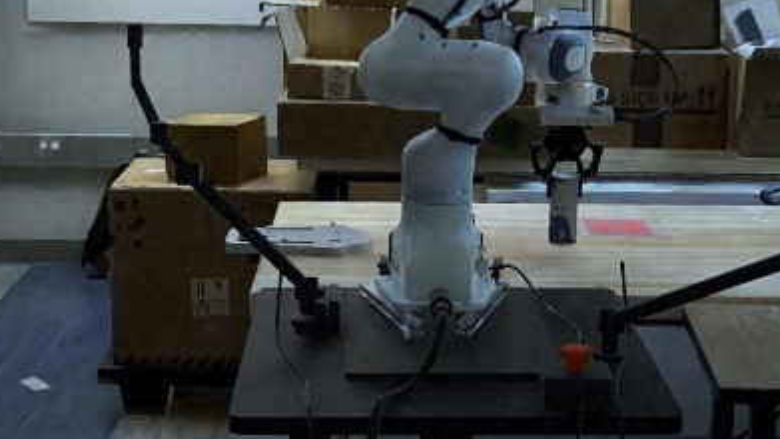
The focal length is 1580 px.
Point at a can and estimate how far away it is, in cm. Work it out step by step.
Pixel: (559, 202)
Edge pixels: (563, 171), (563, 246)
Size in the image = 246 - 171 = 75 px
Physical size ~ 14.1 cm
Distance from the camera = focal length * physical size / size in the image = 1580 * 14.1 / 75 = 297.0 cm
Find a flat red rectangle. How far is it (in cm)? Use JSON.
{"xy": [641, 230], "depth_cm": 323.4}
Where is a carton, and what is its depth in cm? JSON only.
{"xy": [637, 0], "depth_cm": 415.0}
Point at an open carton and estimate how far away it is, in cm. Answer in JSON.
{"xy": [332, 52], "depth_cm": 436.0}
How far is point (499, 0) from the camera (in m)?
2.803
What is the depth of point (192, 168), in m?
2.335
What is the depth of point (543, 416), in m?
2.082
